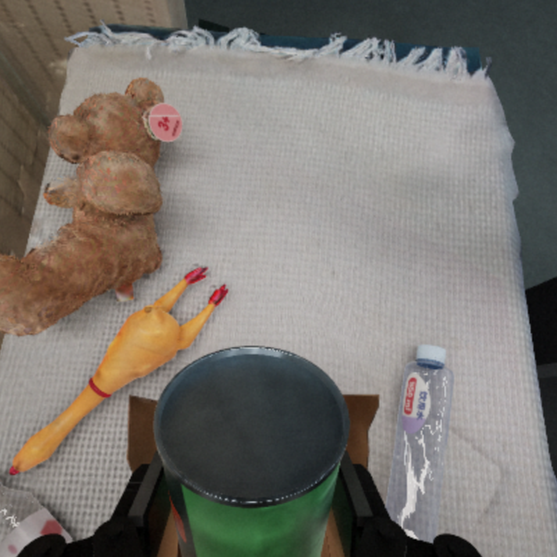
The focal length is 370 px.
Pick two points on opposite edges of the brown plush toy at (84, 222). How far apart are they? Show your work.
True span ≈ 33.7 cm
Opposite edges: (4, 334), (170, 104)
Span in pixels = sqrt((170 - 4)^2 + (334 - 104)^2) = 284 px
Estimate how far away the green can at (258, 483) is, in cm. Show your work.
True span ≈ 5.7 cm
Opposite edges: (162, 464), (331, 499)
Span in pixels = sqrt((331 - 162)^2 + (499 - 464)^2) = 173 px
Depth = focal length * true span / span in pixels = 370 * 5.7 / 173 = 12.2 cm
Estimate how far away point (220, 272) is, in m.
0.526
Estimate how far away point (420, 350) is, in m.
0.464
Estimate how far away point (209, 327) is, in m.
0.504
